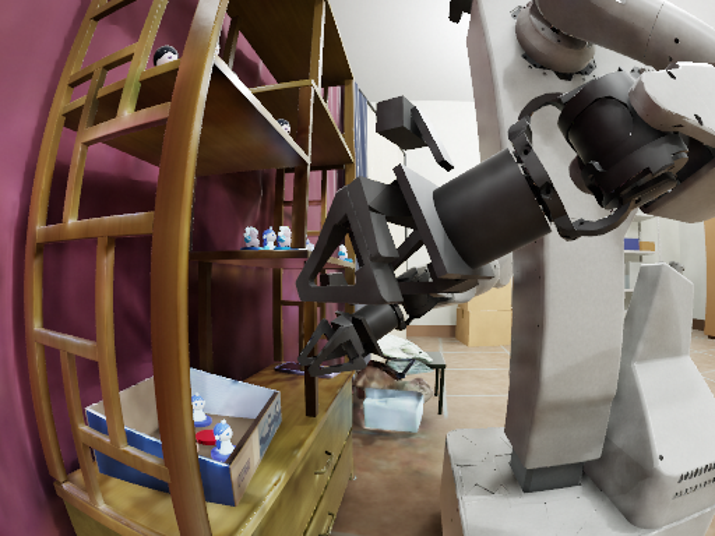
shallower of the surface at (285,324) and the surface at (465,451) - the surface at (465,451)
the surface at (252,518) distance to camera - 29.1 centimeters
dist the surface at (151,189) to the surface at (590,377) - 79.9 centimeters
